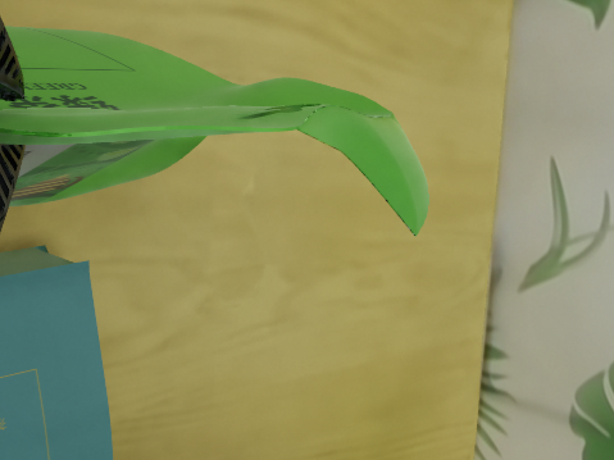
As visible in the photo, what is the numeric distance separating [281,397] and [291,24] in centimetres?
22.6

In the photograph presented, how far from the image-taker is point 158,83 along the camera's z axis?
0.295m

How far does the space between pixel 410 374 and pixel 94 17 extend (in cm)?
32.8

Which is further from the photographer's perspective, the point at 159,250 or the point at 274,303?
the point at 274,303

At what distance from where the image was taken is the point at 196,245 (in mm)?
577

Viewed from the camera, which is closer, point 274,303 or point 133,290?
point 133,290

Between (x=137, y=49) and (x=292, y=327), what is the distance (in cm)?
32.7

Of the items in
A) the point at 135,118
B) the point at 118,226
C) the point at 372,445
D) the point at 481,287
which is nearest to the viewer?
the point at 135,118

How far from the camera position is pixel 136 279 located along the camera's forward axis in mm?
555

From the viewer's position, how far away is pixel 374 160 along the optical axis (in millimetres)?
226

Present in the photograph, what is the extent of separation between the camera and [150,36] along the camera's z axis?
0.543 m

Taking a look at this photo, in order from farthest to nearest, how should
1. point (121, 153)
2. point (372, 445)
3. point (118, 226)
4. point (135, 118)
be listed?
point (372, 445) > point (118, 226) > point (121, 153) > point (135, 118)

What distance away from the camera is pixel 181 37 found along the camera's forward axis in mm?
555

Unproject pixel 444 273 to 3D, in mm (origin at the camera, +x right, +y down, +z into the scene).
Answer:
(97, 31, 713)

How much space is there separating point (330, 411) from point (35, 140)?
0.527m

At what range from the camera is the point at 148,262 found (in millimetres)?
558

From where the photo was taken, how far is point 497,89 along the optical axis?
0.727 metres

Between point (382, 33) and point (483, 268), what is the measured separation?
0.646ft

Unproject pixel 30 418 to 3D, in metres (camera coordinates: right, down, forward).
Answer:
(-0.116, 0.080, 0.437)

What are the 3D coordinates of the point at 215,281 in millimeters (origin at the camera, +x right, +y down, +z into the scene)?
(-52, 30, 588)

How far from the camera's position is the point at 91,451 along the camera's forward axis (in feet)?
1.493

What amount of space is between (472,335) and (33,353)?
387mm

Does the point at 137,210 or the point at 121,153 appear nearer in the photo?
the point at 121,153
